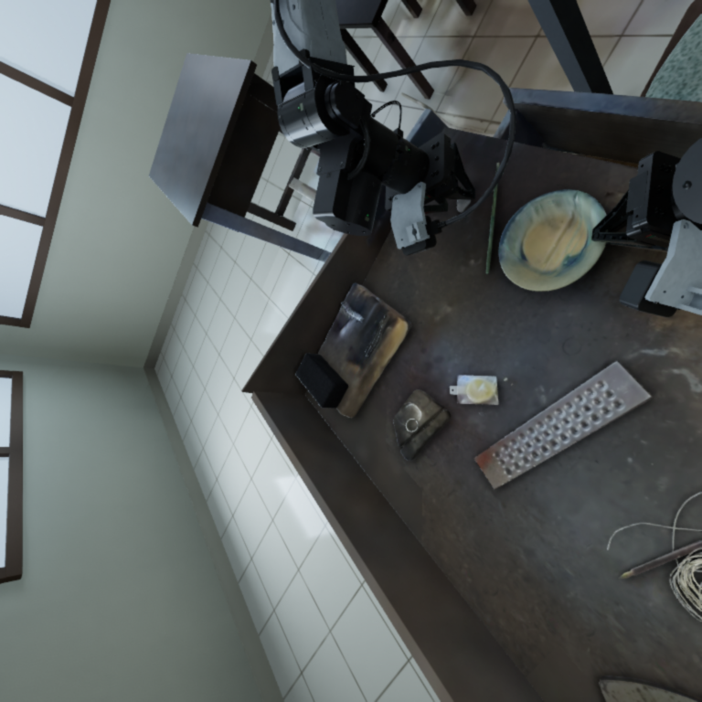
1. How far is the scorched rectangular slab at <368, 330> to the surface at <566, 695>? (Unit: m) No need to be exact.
Roughly 0.50 m.
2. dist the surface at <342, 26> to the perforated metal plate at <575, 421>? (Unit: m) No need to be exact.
1.80 m
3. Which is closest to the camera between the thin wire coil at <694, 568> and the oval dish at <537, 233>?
The thin wire coil.
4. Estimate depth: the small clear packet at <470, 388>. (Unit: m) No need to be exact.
0.53 m.
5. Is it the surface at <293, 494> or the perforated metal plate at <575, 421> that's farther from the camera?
My answer is the surface at <293, 494>.
